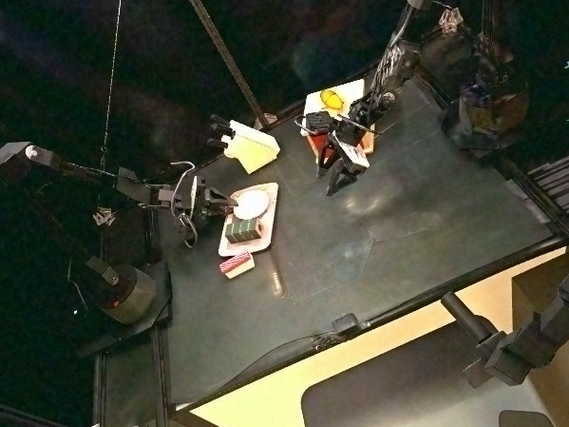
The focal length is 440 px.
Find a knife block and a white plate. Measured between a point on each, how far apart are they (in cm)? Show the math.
Knife block: pixel (252, 145), depth: about 117.4 cm
White plate: pixel (251, 200), depth: about 116.6 cm
Gap across the image: about 14.7 cm
Depth gap = 117.4 - 116.6 = 0.8 cm
Distance = sqrt(gap across the image^2 + depth gap^2) = sqrt(14.7^2 + 0.8^2) = 14.7 cm
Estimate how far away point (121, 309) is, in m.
1.02
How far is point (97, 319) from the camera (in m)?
1.06
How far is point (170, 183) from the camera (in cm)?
137.1
